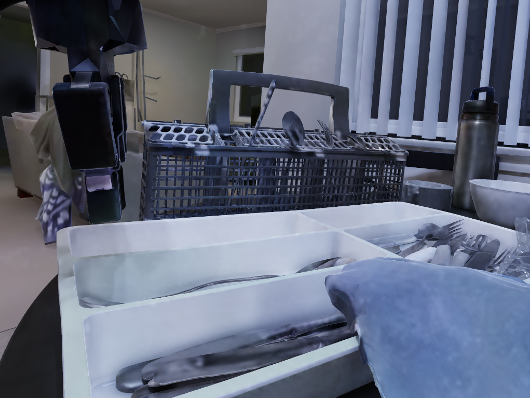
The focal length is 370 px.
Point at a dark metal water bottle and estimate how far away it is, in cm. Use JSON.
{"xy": [471, 162], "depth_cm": 82.2}
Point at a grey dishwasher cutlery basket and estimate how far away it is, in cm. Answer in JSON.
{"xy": [217, 129], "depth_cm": 57.9}
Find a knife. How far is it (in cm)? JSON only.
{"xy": [198, 368], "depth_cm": 21.8}
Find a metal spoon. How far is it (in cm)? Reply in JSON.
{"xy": [293, 130], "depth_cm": 56.7}
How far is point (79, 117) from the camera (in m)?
0.223
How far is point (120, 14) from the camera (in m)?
0.256
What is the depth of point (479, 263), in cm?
38.1
